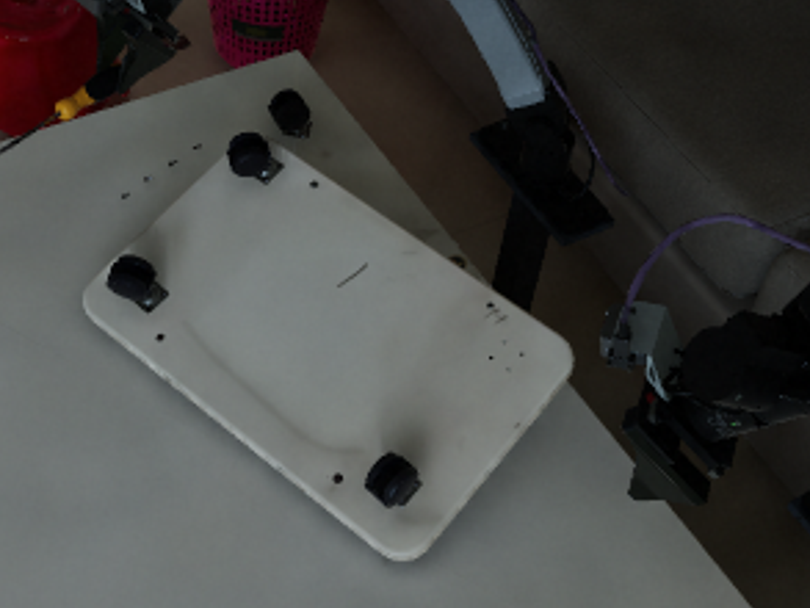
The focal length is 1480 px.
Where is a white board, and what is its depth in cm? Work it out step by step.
Pixel: (374, 346)
Edge pixels: (240, 440), (407, 232)
Span in the image = sqrt((407 - 240)^2 + (440 - 232)^2) = 267 px
True span: about 29.9 cm
Depth = focal length * true span / span in the image = 1480 * 29.9 / 267 = 165.7 cm
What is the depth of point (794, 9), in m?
2.206
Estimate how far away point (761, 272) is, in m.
1.918
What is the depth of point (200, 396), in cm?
156.6
